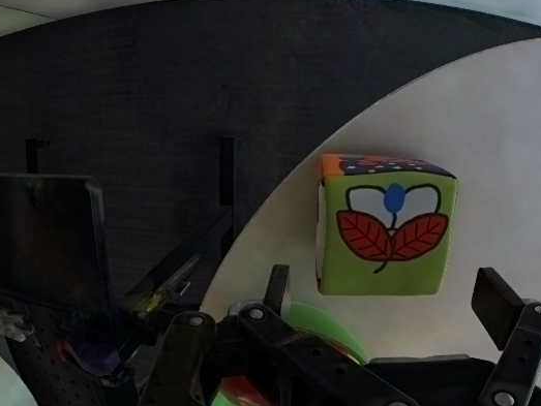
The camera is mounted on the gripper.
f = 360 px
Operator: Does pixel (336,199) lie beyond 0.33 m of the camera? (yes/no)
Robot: No
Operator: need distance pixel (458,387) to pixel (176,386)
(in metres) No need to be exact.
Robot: About 0.07 m
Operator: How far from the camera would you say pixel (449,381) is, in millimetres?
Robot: About 78 mm
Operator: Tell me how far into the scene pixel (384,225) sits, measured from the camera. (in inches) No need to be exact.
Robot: About 8 in
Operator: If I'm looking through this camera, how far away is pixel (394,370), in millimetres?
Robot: About 86 mm
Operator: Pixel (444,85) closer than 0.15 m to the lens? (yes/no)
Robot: No
